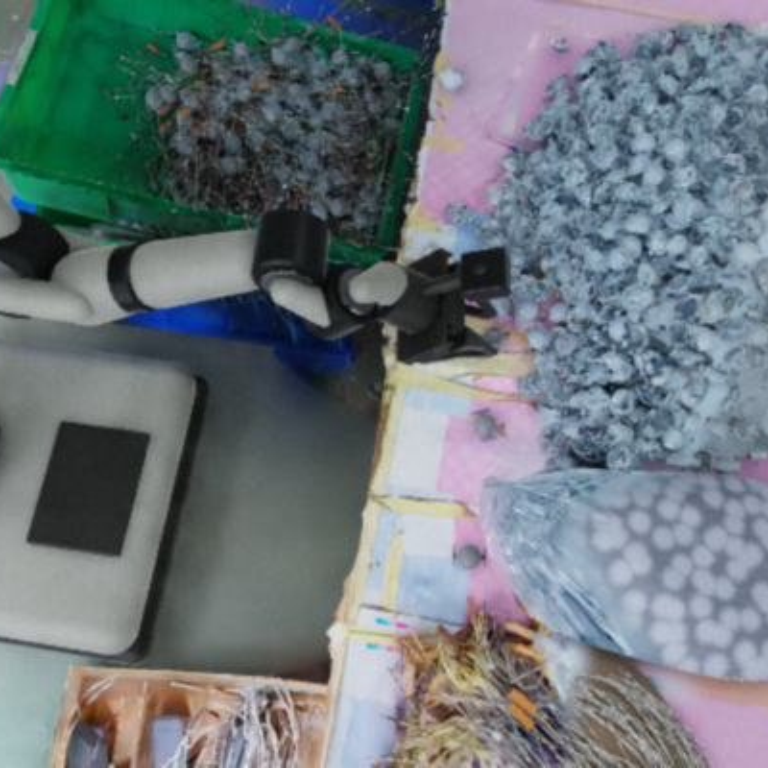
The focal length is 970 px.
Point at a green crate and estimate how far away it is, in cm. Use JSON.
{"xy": [114, 81], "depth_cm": 146.4}
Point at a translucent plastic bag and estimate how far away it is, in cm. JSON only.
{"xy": [596, 563], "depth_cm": 87.4}
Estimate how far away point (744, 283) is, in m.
0.940
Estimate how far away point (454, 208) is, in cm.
106.9
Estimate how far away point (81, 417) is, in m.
1.553
